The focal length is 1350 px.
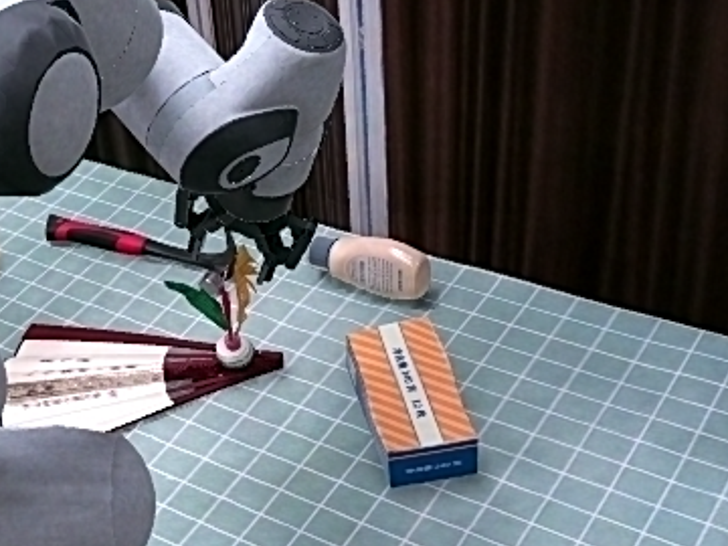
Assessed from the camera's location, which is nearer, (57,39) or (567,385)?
(57,39)

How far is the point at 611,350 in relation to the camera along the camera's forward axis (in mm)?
1541

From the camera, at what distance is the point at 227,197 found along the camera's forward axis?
122.8 centimetres

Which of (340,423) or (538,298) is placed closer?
(340,423)

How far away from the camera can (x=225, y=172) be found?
1.07 m

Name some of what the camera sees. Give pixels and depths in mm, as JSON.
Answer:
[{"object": "squeeze bottle", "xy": [395, 269], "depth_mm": 1589}, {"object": "folding fan", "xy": [75, 377], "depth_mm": 1492}, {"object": "colourful feather shuttlecock", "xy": [237, 348], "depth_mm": 1498}]

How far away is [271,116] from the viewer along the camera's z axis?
3.541ft

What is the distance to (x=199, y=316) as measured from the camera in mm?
1615

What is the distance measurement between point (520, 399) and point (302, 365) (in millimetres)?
242

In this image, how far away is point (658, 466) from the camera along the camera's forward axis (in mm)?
1398

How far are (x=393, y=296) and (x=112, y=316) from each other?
1.111 ft

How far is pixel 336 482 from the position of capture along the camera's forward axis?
4.563 ft

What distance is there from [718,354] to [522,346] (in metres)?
0.20

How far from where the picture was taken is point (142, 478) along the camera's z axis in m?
0.89

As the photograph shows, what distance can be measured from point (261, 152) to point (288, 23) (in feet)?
0.34

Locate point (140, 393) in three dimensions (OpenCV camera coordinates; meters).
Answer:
(-0.250, 0.136, 1.504)

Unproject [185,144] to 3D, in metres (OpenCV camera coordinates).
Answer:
(-0.140, -0.101, 1.056)

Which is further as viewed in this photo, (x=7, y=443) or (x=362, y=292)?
(x=362, y=292)
